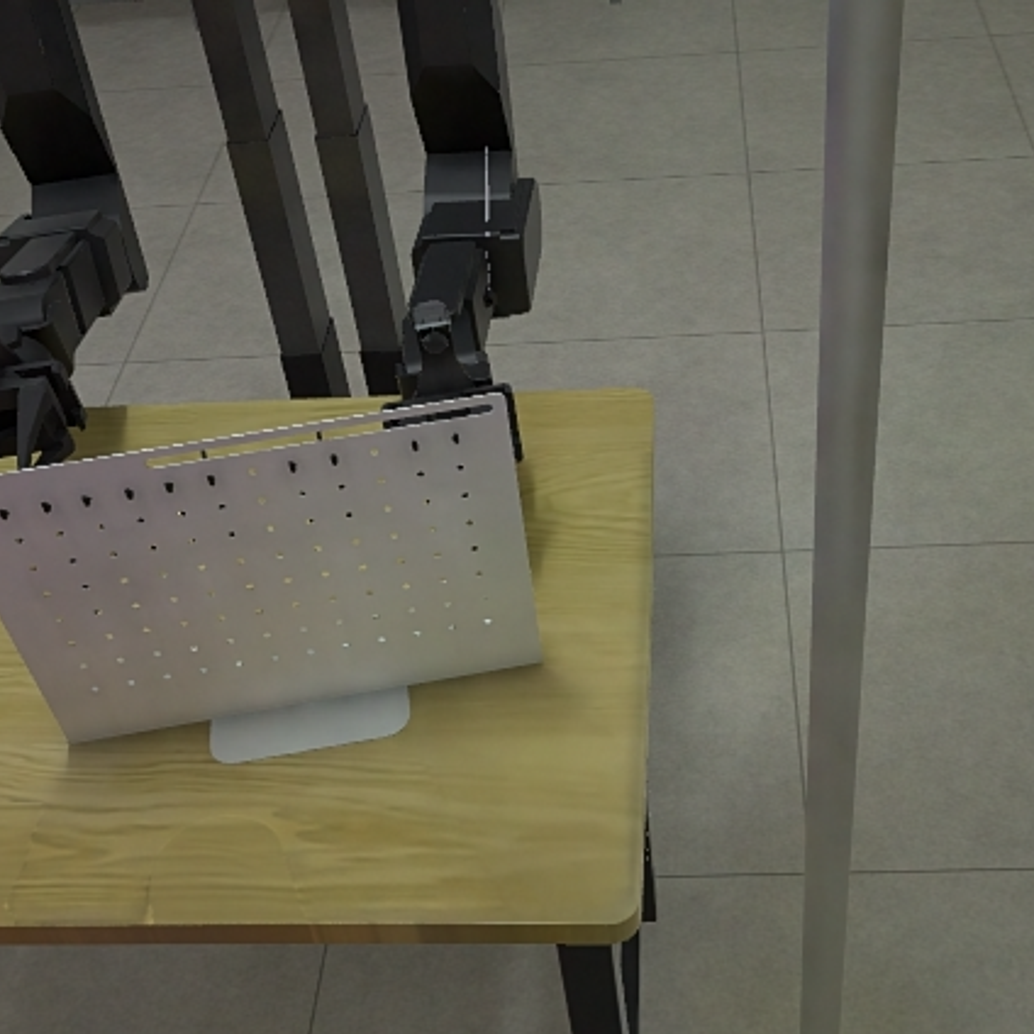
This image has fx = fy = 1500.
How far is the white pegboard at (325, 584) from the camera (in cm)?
102.1
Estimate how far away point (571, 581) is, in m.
1.20
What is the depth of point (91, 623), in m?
1.02
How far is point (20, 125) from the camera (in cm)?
140.3
